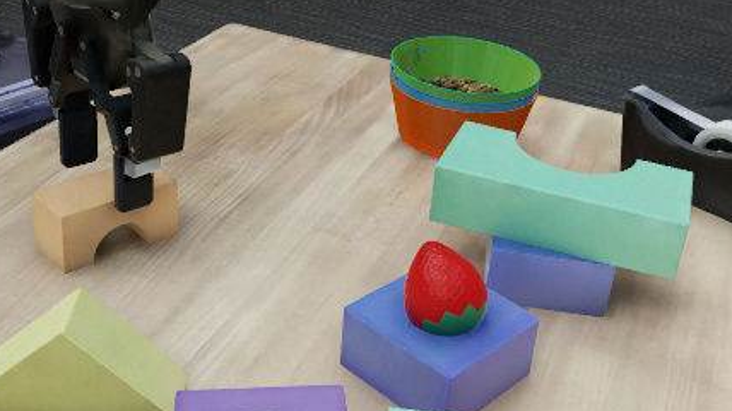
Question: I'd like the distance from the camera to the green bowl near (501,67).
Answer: 31.6 inches

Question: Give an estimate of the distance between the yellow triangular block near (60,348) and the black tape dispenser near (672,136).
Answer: 18.1 inches

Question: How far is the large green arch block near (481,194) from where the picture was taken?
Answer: 22.6 inches

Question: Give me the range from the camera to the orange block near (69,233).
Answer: 22.6 inches

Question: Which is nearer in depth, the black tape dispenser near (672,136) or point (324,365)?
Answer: point (324,365)

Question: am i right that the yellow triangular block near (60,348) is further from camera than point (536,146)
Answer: no

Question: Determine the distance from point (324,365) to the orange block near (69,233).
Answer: 6.6 inches

